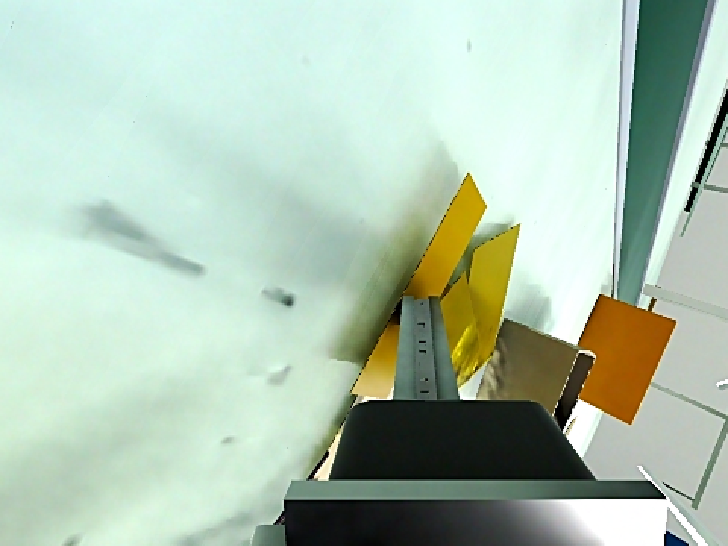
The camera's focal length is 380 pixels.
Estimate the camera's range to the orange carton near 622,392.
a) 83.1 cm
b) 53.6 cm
b) 53.6 cm
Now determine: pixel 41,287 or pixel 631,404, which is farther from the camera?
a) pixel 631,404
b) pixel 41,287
a) pixel 631,404
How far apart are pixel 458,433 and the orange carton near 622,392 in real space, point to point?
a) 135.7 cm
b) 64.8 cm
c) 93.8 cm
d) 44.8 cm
b) 64.8 cm
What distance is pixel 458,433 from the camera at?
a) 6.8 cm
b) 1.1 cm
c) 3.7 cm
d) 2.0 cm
c) 3.7 cm
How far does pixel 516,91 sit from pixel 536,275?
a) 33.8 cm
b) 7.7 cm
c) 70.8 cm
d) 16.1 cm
d) 16.1 cm
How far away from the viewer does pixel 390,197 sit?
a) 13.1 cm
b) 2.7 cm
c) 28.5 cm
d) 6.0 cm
a) 13.1 cm
